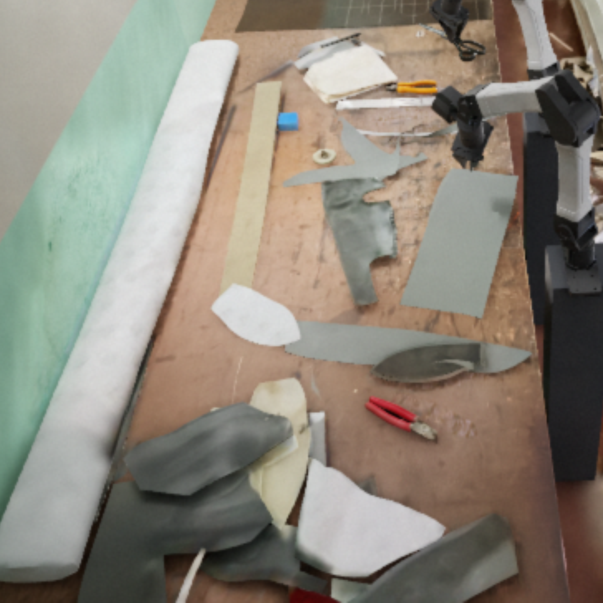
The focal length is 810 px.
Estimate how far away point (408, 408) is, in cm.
158.6
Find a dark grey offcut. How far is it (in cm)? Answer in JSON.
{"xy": [229, 519], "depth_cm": 141.7}
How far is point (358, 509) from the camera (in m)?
1.422
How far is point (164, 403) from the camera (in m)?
1.648
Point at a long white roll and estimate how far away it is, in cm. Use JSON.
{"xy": [33, 539], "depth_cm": 137.3}
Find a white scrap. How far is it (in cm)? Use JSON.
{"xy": [325, 525], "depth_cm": 139.8}
